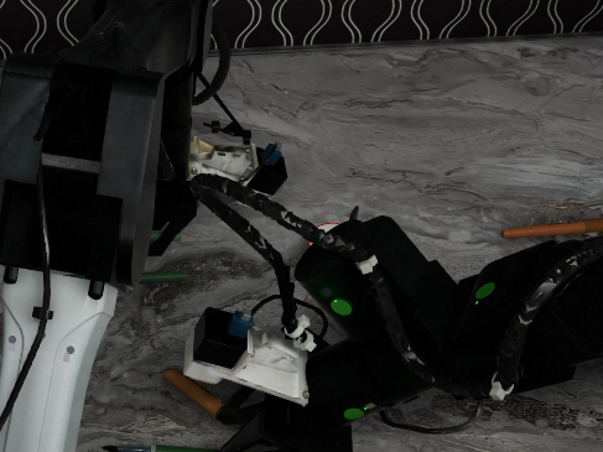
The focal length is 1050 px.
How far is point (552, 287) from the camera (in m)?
0.570
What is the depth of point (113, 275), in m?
0.604
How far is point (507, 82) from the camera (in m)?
1.159
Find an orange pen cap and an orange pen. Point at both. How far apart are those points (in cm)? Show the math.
Orange pen cap: pixel (177, 377), depth ≈ 88.3 cm
Orange pen: pixel (526, 233), depth ≈ 100.1 cm
Offset across the image ≈ 36.1 cm
Depth offset = 100.1 − 88.3 = 11.8 cm
Total distance = √(offset across the image² + depth offset²) = √(36.1² + 11.8²) = 38.0 cm
